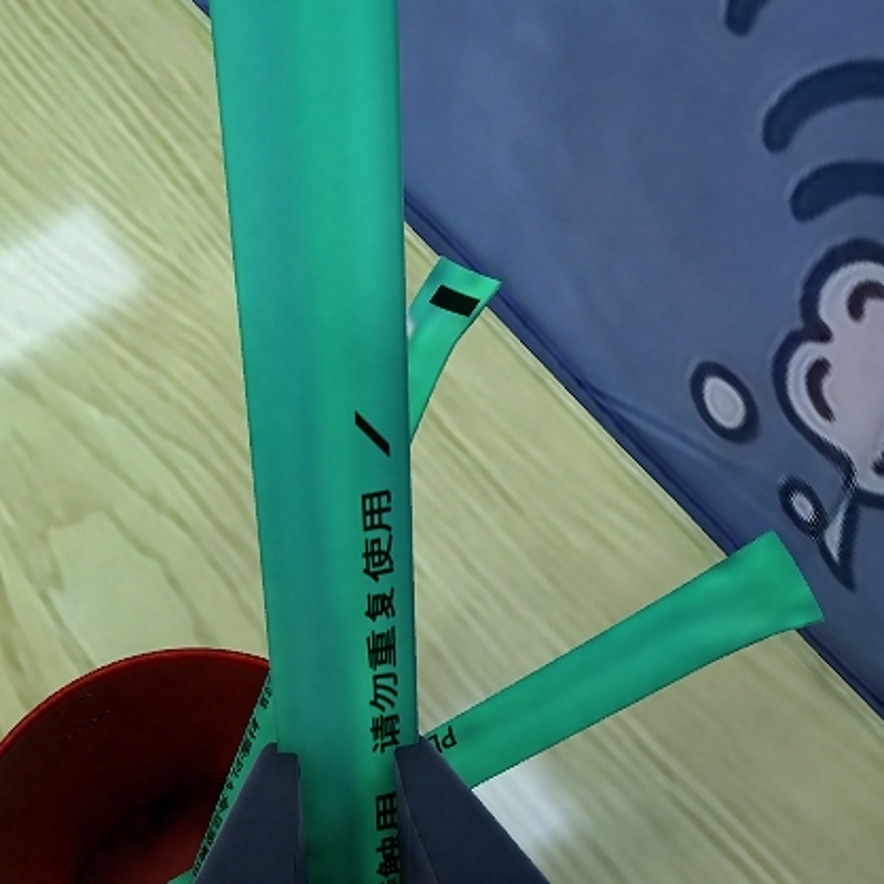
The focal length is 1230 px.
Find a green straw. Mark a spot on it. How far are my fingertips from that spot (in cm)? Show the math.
Where the fingertips would meet: pixel (346, 790), depth ≈ 11.4 cm
Green straw: pixel (324, 533), depth ≈ 9.7 cm
Forward = object depth - fingertip depth = 9.7 - 11.4 = -1.7 cm
Right of the fingertips ≈ -0.3 cm
Down from the fingertips ≈ -2.6 cm
Straight-line distance = √(forward² + right² + down²) = √((-1.7)² + (-0.3)² + (-2.6)²) = 3.1 cm
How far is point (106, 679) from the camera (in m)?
0.259
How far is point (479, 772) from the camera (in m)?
0.221
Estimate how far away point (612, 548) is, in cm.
39.0
